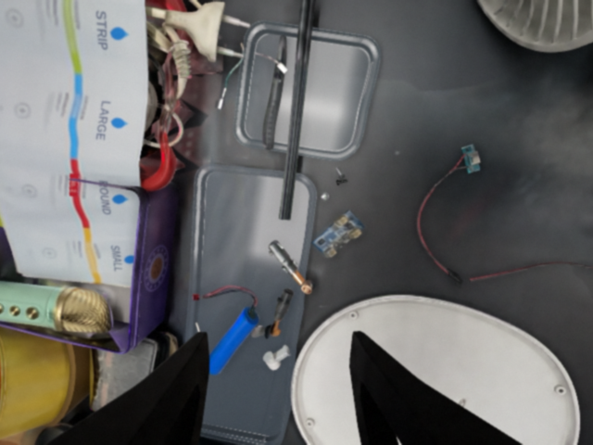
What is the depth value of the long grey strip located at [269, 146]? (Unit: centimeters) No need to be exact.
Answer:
It's roughly 27 centimetres from the lens.
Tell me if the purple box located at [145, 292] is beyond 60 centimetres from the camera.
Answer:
no
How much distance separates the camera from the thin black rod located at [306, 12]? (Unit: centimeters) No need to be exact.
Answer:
Close to 25 centimetres.
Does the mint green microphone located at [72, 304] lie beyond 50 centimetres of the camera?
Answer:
no
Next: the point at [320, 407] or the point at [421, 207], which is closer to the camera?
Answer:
The point at [421, 207] is nearer the lens.
